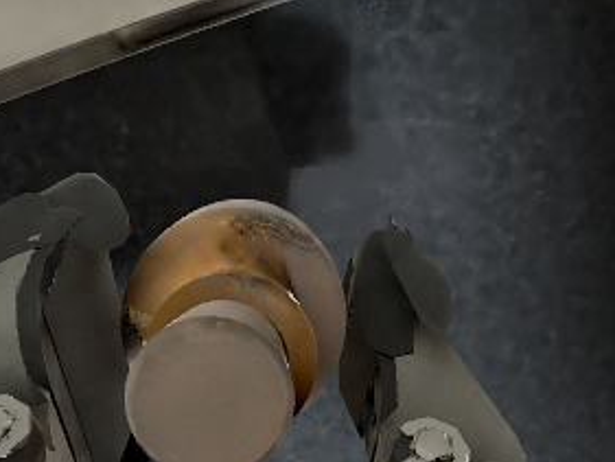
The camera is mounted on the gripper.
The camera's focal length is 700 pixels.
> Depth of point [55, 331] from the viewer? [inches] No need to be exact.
3
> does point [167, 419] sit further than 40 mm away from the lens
Yep.
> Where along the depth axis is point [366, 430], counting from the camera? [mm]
116
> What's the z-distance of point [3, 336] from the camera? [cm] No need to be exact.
8
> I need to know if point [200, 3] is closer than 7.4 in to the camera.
Yep.
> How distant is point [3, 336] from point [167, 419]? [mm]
31
